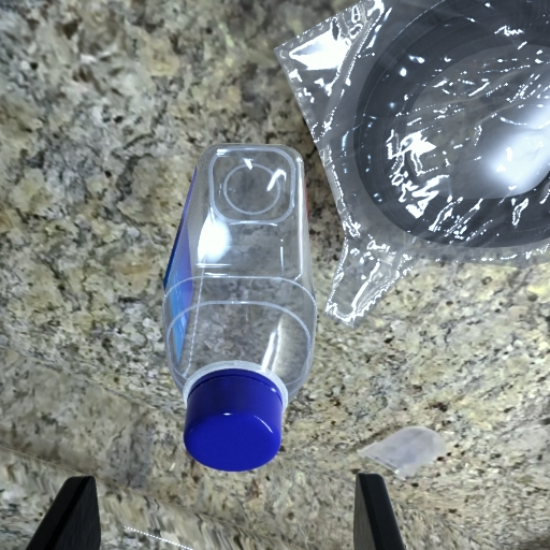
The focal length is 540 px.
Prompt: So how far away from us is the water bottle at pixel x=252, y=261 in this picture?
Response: Approx. 20.1 cm

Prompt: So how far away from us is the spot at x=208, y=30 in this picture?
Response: Approx. 26.2 cm

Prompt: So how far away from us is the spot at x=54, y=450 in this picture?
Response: Approx. 35.7 cm

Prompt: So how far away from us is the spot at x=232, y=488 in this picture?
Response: Approx. 41.5 cm

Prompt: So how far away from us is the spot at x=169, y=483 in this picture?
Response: Approx. 38.7 cm

